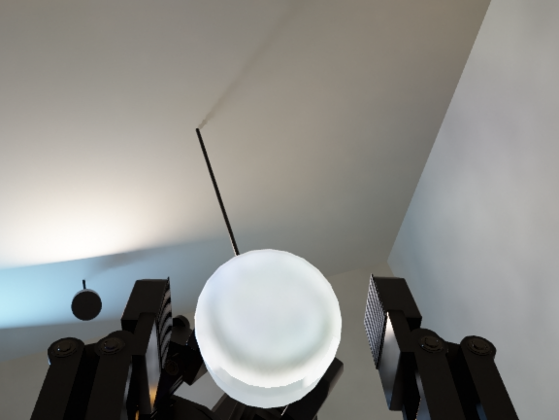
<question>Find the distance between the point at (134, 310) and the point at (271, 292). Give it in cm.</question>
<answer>3.4 cm</answer>
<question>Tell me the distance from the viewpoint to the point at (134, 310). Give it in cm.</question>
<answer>12.8 cm</answer>
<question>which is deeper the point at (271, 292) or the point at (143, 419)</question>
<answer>the point at (143, 419)</answer>
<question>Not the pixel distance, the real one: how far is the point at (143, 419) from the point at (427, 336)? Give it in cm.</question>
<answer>11.3 cm</answer>
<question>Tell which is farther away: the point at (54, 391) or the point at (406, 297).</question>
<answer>the point at (406, 297)</answer>
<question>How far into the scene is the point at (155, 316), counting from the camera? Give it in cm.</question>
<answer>12.7 cm</answer>
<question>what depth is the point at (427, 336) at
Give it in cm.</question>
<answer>12.1 cm</answer>
